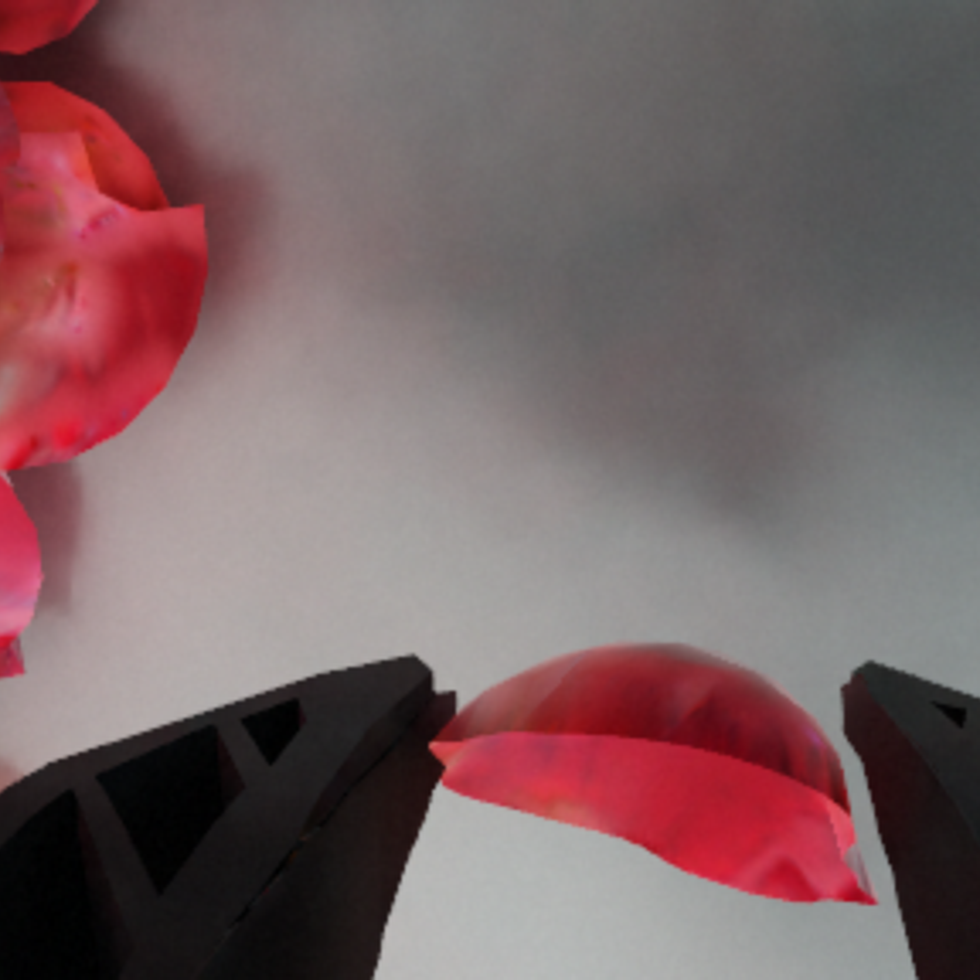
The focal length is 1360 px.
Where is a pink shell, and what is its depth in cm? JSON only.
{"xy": [597, 740], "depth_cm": 13.0}
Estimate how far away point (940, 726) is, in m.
0.108
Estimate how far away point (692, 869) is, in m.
0.136
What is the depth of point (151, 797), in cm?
9.9
